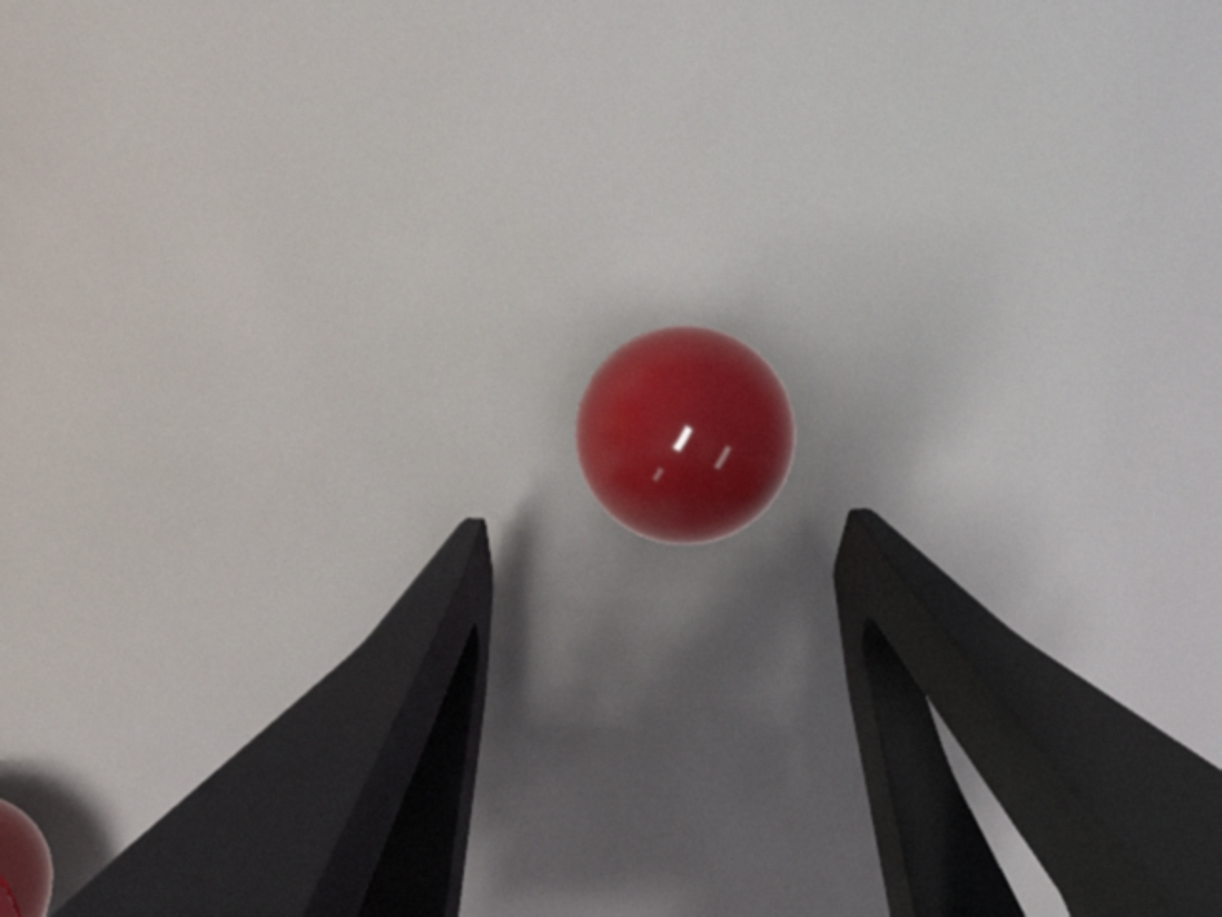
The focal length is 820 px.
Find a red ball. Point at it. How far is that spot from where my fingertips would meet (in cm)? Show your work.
Where the fingertips would meet: at (663, 544), depth ~ 12.0 cm
Red ball: at (650, 455), depth ~ 11.6 cm
Ahead = object depth - fingertip depth = 11.6 - 12.0 = -0.4 cm
Right of the fingertips ~ -0.2 cm
Down from the fingertips ~ -1.3 cm
Total distance = sqrt(ahead**2 + right**2 + down**2) = sqrt((-0.4)**2 + (-0.2)**2 + (-1.3)**2) = 1.4 cm
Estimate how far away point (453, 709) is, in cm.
10.7
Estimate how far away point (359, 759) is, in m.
0.07
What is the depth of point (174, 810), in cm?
6.4
